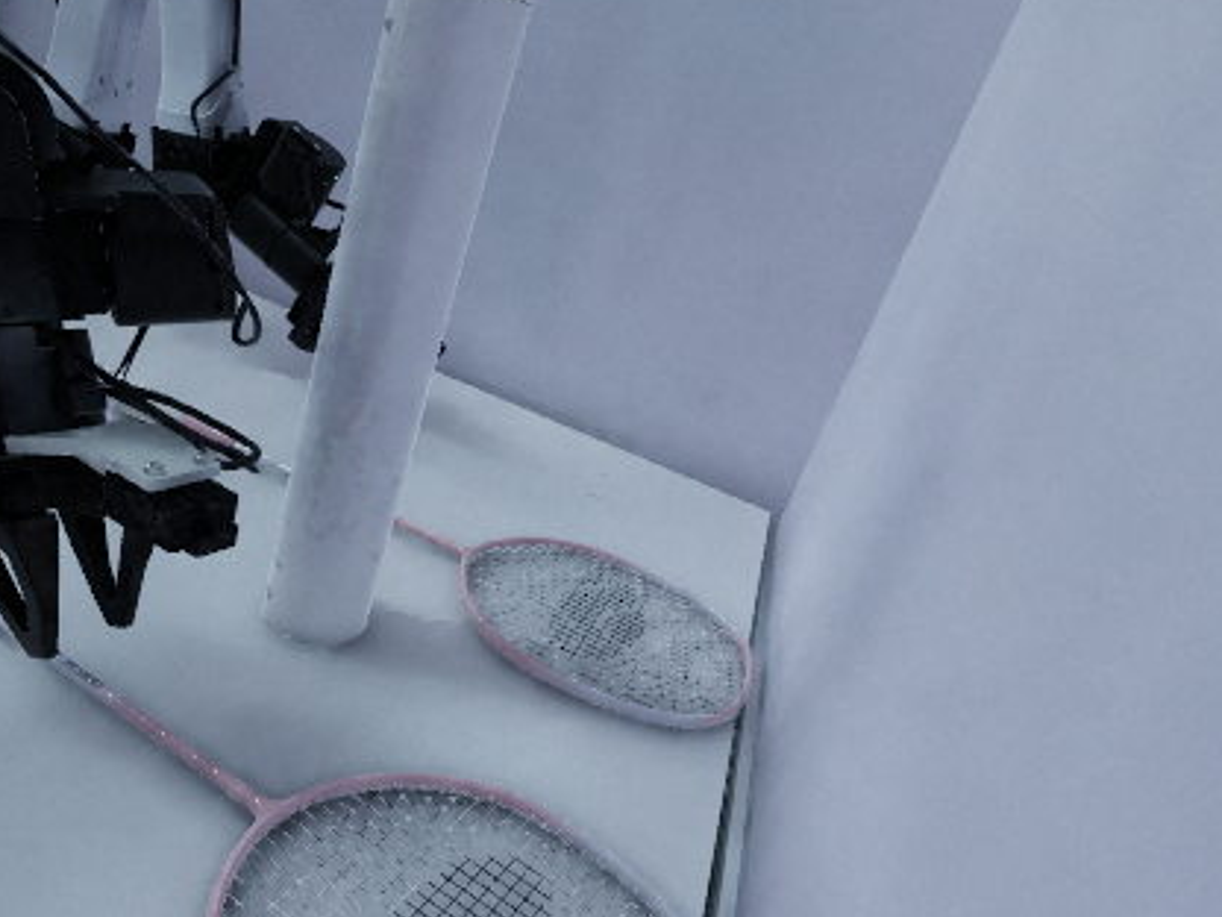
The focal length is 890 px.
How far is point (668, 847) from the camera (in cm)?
52.2
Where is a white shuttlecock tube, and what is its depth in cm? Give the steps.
Position in the image: (353, 454)
Opposite edges: (326, 295), (445, 325)
Size in the image = √((445 − 326)² + (325 − 295)²) = 123 px
Real size ≈ 6.4 cm
Distance = focal length × real size / size in the image = 890 × 6.4 / 123 = 46.3 cm
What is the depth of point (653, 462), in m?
1.059
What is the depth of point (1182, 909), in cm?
18.7
